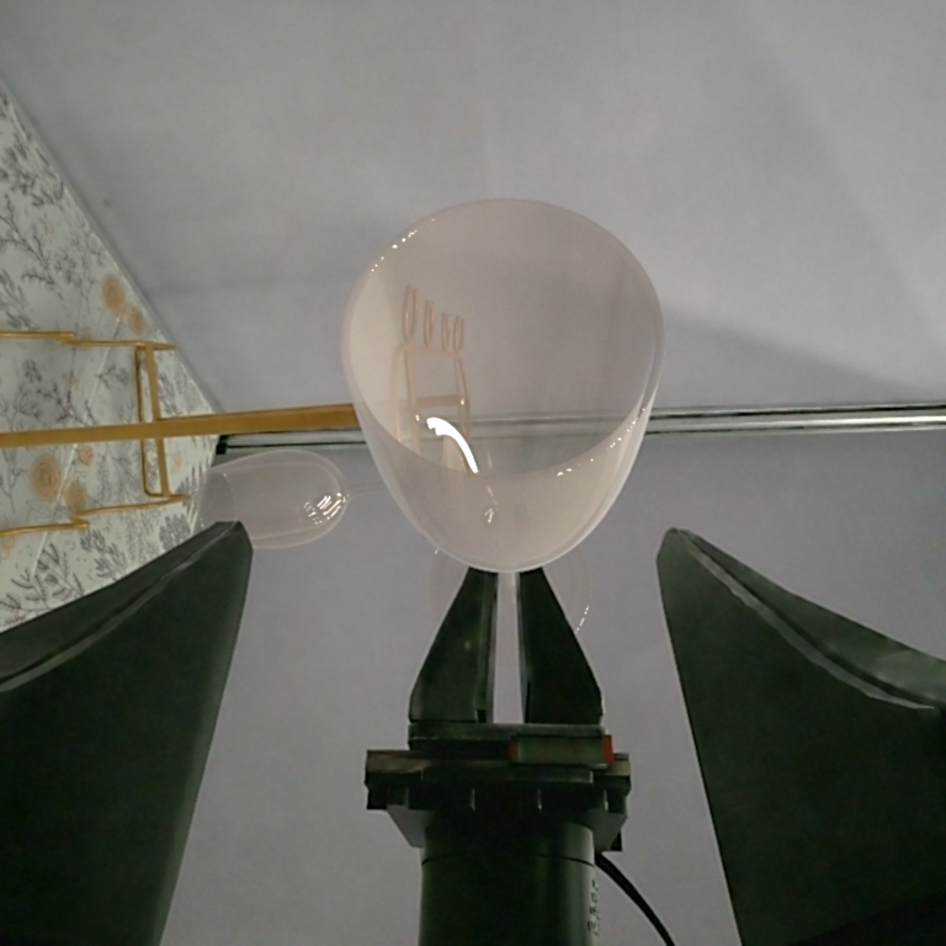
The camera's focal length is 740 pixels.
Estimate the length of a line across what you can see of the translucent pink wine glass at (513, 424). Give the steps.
Actual size ≈ 5.0 cm
Edge pixels: (381, 475), (662, 367)
Size in pixels = √((662 - 381)² + (475 - 367)²) = 301 px
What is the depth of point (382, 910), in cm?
70.5
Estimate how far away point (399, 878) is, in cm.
71.8
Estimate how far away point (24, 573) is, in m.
0.580
